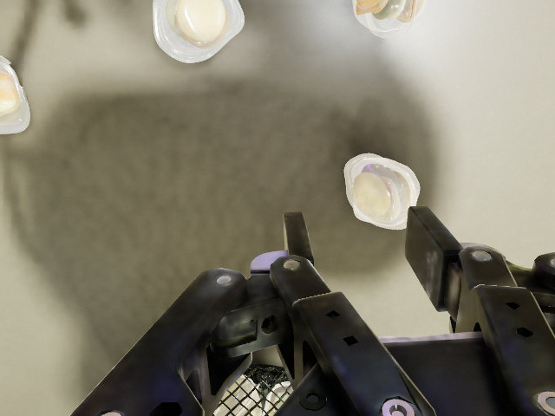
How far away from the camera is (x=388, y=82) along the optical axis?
252 millimetres

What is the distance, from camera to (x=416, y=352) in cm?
9.3

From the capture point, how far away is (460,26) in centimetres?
24.4

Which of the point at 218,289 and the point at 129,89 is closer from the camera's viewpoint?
the point at 218,289

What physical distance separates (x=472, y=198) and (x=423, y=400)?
226mm

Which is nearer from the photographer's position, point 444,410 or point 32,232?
point 444,410

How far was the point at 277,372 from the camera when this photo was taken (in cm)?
30.9

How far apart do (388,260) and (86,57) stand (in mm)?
214

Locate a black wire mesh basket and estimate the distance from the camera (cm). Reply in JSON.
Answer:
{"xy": [262, 367], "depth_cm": 30.2}

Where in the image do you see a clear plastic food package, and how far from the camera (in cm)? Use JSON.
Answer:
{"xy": [387, 206], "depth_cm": 23.9}

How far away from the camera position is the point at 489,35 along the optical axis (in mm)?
245

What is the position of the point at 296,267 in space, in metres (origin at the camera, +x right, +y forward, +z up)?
(0.005, 0.121, -0.016)

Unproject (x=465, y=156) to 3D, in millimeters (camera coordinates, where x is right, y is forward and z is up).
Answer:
(112, 267, 31)

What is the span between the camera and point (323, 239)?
28.1 cm

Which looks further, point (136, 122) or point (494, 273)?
point (136, 122)

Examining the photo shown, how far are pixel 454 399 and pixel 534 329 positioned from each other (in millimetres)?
23

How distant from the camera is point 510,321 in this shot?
0.091 metres

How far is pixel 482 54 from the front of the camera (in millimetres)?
248

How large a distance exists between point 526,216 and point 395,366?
0.242m
